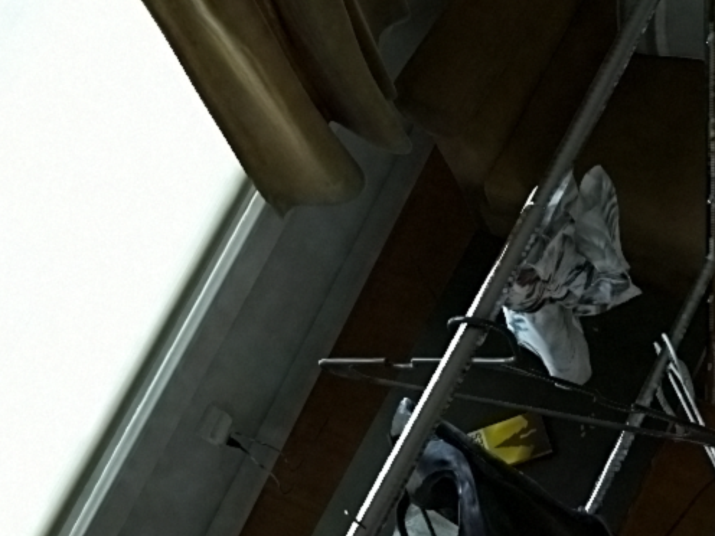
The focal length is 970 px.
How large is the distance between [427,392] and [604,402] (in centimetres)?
19.6

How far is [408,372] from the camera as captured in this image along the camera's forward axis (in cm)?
208.1

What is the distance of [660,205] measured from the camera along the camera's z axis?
2.057m

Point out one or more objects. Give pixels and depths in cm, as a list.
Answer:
- clothes rack (502,280): 78.0 cm
- patterned cloth (558,265): 83.5 cm

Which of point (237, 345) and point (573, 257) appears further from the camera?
point (237, 345)

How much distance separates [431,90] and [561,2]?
1.569 feet

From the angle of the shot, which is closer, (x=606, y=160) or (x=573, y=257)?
(x=573, y=257)

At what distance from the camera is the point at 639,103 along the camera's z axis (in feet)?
7.176

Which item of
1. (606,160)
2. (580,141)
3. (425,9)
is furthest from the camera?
(425,9)

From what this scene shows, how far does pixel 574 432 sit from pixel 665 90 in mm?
814

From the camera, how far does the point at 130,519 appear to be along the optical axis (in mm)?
2090

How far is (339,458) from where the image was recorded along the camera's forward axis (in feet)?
8.312

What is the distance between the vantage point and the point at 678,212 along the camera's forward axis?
2.033m

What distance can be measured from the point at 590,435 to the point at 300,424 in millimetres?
951

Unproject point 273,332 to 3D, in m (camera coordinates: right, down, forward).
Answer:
(-0.207, 0.159, 2.391)

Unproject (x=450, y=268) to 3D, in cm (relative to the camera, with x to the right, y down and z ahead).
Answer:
(25.6, 0.3, 267.4)

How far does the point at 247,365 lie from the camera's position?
2.329 meters

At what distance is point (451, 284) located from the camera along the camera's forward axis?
2139 mm
